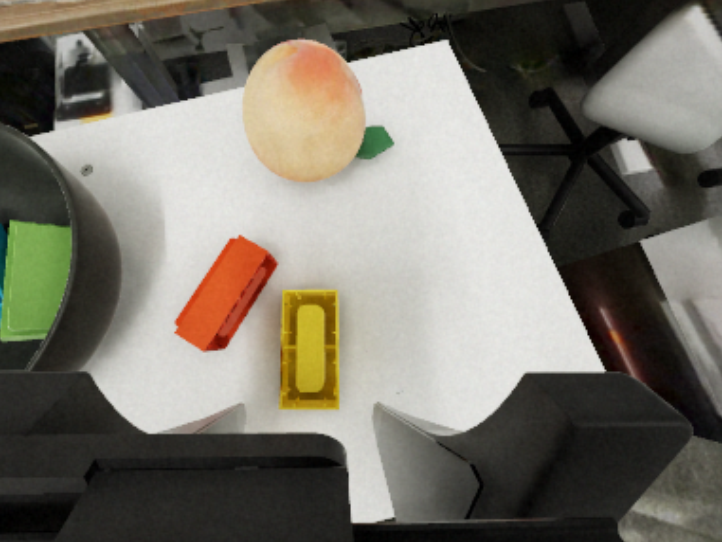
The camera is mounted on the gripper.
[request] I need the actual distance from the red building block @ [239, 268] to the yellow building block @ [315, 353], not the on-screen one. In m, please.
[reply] roughly 0.062 meters
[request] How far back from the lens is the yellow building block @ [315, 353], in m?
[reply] The camera is 0.169 meters from the yellow building block @ [315, 353].
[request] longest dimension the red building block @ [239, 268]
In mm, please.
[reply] around 62 millimeters
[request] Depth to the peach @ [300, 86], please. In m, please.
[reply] I'd estimate 0.147 meters.
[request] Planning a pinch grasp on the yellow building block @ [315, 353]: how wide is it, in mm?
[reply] I'd say 35 millimeters.
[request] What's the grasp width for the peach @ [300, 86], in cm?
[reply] Probably around 6.7 centimeters.
